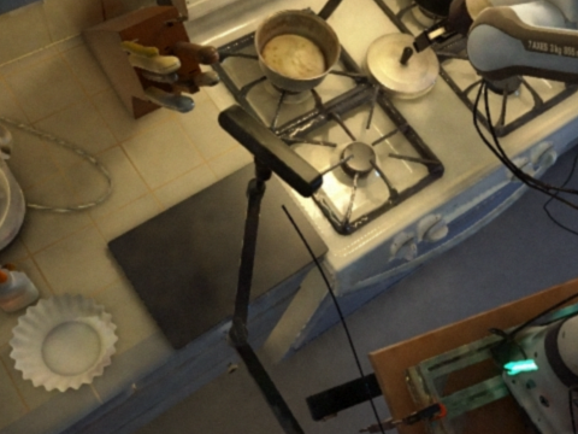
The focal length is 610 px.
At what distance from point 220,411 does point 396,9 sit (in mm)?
1223

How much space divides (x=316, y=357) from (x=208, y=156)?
39.89 inches

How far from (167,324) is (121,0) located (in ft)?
2.061

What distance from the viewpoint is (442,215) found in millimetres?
1201

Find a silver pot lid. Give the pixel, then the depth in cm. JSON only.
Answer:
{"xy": [407, 81], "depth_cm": 122.6}

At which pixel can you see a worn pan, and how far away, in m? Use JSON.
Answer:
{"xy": [314, 50], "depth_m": 1.224}

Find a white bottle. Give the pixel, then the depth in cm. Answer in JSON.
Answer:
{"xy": [11, 283], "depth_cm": 86.4}

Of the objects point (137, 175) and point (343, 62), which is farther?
point (343, 62)

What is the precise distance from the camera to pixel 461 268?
7.010 feet

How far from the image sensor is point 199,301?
100.1 centimetres

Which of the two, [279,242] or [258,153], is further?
[279,242]

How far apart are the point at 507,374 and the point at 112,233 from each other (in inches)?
30.10

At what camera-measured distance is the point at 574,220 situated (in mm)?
2291

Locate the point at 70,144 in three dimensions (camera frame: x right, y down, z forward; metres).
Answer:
(-0.387, -0.129, 1.081)

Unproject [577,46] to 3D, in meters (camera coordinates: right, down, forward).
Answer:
(0.344, -0.203, 0.730)

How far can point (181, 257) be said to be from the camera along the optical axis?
1.025 metres

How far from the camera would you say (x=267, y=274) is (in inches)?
40.90

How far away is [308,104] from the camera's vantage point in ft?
4.077

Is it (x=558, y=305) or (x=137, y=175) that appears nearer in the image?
(x=137, y=175)

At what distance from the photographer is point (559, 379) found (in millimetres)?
1053

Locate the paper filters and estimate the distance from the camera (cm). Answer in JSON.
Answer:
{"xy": [62, 342], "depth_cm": 95.0}
